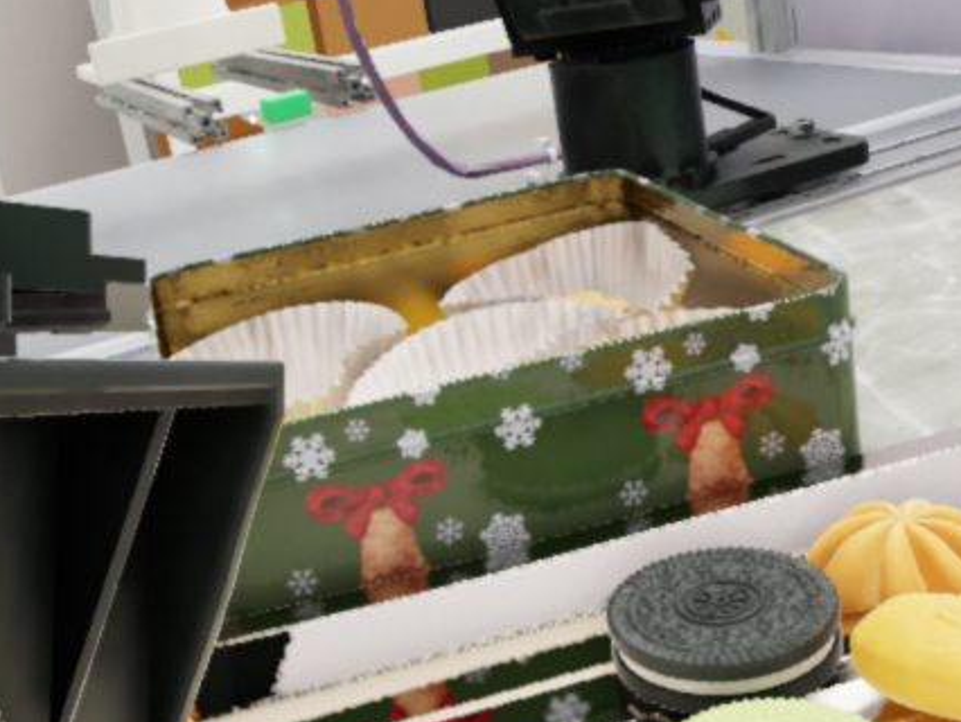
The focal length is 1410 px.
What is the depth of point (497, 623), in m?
0.316
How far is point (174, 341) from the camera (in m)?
0.473
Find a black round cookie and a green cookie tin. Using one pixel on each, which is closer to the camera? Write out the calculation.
Black round cookie: pixel (743, 648), depth ~ 27.0 cm
Green cookie tin: pixel (431, 463), depth ~ 32.1 cm
Depths: 27.0 < 32.1
Answer: black round cookie
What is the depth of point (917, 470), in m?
0.334
